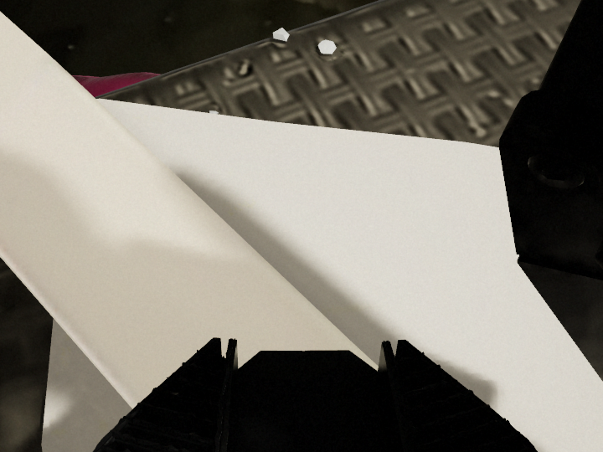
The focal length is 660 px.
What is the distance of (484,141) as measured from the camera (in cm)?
21.8

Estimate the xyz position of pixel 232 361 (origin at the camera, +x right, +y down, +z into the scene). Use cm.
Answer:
(-1.2, 2.4, 11.8)

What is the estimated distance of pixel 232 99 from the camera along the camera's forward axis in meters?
0.22

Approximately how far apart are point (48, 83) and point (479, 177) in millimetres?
133

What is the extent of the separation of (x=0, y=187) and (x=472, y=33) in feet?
0.56

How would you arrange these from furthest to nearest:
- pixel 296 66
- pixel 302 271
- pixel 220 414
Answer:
pixel 296 66 → pixel 302 271 → pixel 220 414

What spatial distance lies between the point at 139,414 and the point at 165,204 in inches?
3.04

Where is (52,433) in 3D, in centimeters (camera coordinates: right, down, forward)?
(-6.0, 5.0, 15.6)

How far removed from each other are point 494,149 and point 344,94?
53 mm

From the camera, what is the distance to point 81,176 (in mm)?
181

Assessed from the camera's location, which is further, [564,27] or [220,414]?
[564,27]

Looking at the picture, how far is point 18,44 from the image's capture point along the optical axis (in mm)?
209

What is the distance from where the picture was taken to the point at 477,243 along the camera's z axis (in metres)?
0.19

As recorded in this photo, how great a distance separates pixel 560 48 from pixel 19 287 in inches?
6.70

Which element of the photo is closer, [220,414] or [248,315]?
[220,414]

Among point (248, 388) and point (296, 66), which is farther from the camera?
point (296, 66)

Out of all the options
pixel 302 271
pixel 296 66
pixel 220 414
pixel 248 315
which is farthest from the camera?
pixel 296 66

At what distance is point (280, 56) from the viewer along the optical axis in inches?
9.25

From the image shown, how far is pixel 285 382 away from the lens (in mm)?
124

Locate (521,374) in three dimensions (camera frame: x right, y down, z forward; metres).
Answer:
(0.056, 0.038, 0.169)

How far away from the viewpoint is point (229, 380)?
11.5 cm

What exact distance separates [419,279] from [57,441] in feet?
0.33

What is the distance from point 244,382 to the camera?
0.12 meters
